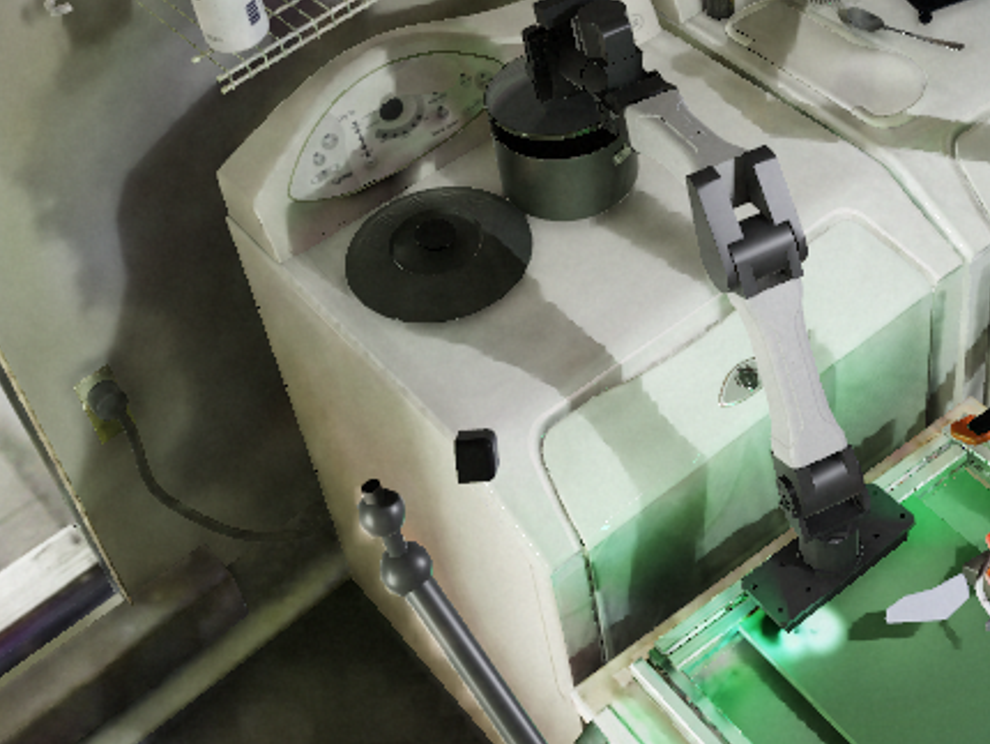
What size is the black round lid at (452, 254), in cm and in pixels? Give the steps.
Real size ≈ 24.4 cm
Endpoints: (345, 254), (531, 254)
Size in pixels = 531 − 345 = 186 px
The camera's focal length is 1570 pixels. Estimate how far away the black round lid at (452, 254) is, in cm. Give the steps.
Depth = focal length × real size ÷ size in pixels = 1570 × 24.4 ÷ 186 = 206.0 cm
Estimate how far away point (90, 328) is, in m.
2.35
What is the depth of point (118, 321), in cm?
237.3
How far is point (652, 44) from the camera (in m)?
2.29
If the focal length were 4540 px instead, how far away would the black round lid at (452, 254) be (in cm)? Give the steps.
Depth = focal length × real size ÷ size in pixels = 4540 × 24.4 ÷ 186 = 595.6 cm
